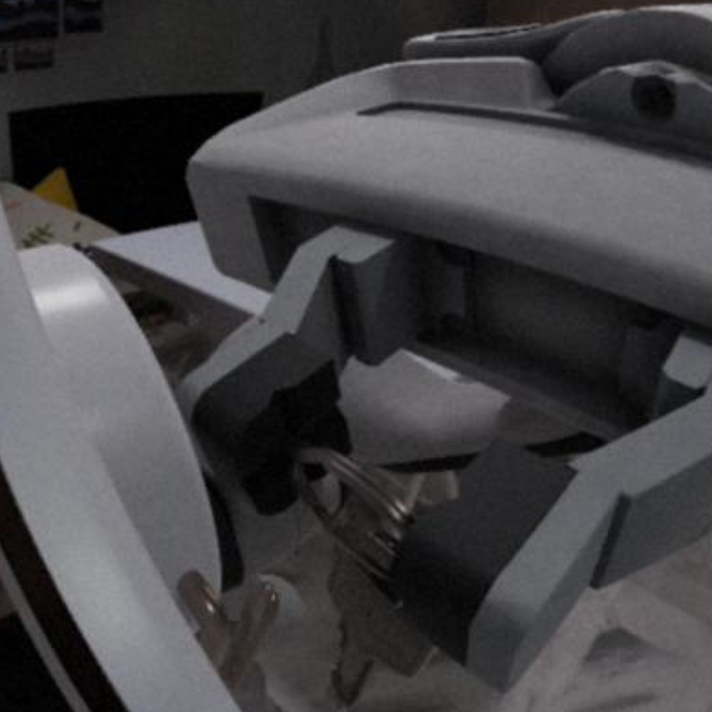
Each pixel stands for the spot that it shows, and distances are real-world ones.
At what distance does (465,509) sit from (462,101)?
0.115 m

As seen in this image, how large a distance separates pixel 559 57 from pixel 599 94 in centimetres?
2.4

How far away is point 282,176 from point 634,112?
7.6 cm

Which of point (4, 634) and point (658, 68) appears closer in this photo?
point (658, 68)

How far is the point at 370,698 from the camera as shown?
3.166 ft

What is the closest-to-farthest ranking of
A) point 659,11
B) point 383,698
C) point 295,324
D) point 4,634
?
point 295,324 < point 659,11 < point 4,634 < point 383,698

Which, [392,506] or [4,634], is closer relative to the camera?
[392,506]

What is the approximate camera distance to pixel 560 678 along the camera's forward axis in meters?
1.005

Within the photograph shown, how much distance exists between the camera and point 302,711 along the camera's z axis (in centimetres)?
92.9

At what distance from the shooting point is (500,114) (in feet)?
0.410

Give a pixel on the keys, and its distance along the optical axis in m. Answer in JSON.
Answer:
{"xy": [361, 634], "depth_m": 0.080}

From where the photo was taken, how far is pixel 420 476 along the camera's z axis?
1124 mm

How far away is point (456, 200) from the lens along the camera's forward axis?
0.277 ft

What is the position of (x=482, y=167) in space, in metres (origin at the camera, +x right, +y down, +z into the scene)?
(0.022, -0.032, 0.092)

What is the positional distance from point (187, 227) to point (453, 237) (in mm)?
1127

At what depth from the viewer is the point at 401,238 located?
92 millimetres

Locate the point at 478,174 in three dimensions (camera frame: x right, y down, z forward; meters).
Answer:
(0.020, -0.030, 0.089)

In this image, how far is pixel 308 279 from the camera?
0.283ft
